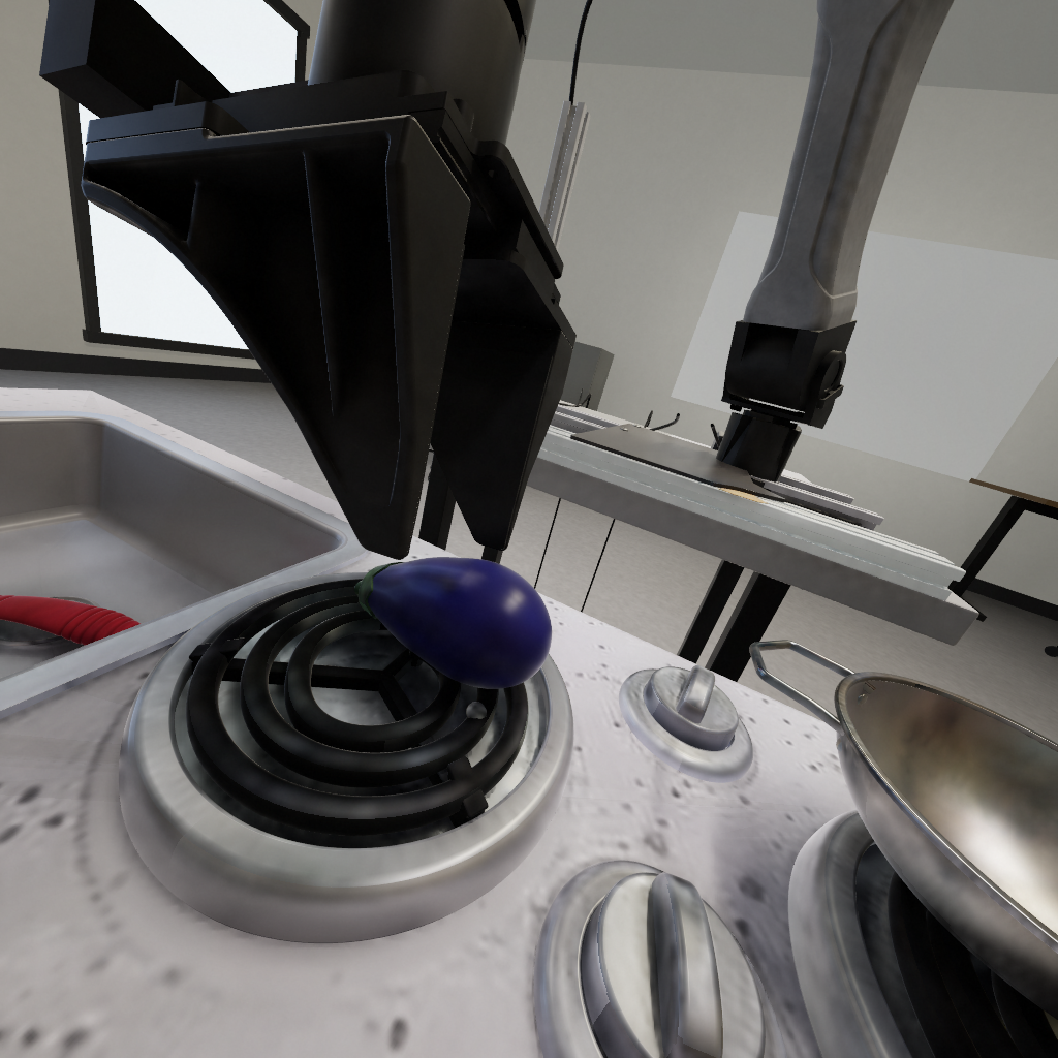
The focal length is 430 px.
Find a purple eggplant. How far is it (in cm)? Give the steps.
Location: (489, 624)
Edge pixels: (423, 660), (494, 562)
Span in pixels = sqrt((494 - 423)^2 + (660 - 562)^2) = 121 px
Actual span: about 3.7 cm
Distance from the camera = focal length * actual span / span in pixels = 430 * 3.7 / 121 = 13.1 cm
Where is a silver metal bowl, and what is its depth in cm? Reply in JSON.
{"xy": [906, 764], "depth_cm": 14.2}
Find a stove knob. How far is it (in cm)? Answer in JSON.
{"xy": [682, 701], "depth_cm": 16.5}
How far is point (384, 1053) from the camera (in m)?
0.079
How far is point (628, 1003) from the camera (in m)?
0.084
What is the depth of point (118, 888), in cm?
8.9
